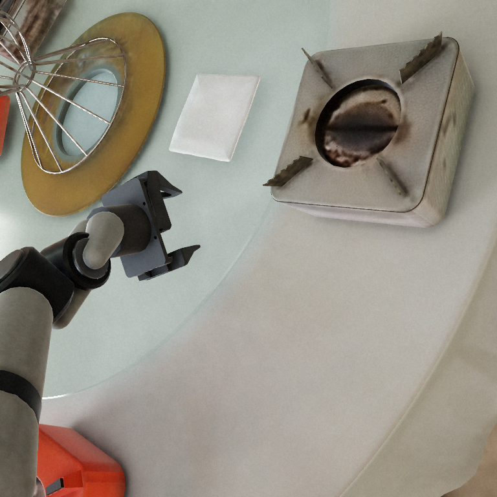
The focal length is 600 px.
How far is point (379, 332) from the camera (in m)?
0.60
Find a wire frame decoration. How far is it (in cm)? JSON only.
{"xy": [15, 90], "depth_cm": 95.3}
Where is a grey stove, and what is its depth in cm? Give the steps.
Pixel: (364, 103)
Edges: (349, 219), (391, 43)
Size in the image = √((391 − 349)² + (219 − 43)²) = 181 px
Real size ≈ 17.9 cm
Distance from the camera = focal length × real size ÷ size in the image = 600 × 17.9 ÷ 181 = 59.3 cm
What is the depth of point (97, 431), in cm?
80.8
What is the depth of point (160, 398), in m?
0.75
